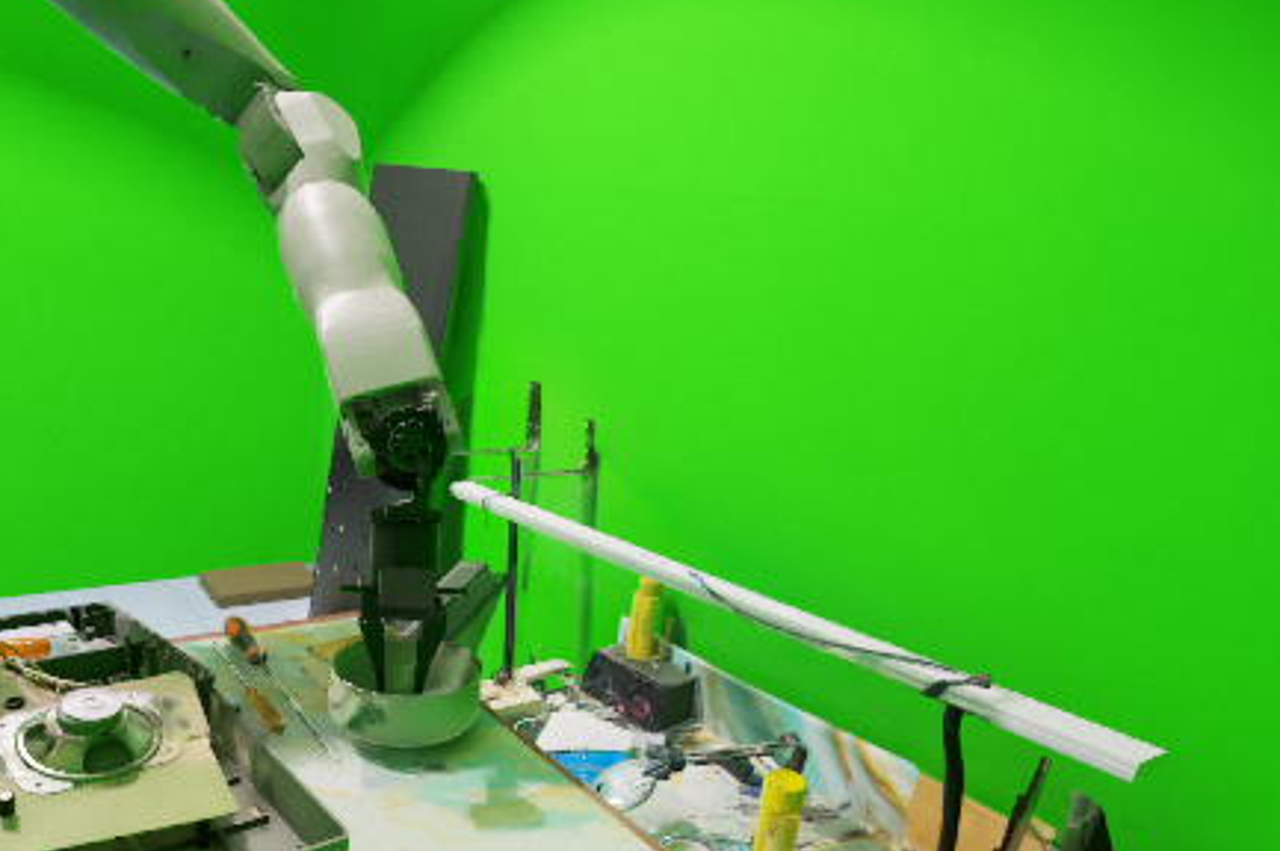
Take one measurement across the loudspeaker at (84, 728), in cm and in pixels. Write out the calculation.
Actual span ≈ 7.1 cm
Edges: (67, 791), (96, 689)
Apparent span = √((96 - 67)² + (791 - 689)²) = 106 px
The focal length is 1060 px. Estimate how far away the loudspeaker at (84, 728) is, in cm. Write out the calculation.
Distance = focal length × actual span / apparent span = 1060 × 7.1 / 106 = 71.0 cm
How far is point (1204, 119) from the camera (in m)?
1.321
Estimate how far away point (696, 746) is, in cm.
207.2
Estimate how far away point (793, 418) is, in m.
1.909
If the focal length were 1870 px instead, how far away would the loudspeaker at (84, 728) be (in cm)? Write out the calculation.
Distance = focal length × actual span / apparent span = 1870 × 7.1 / 106 = 125.3 cm
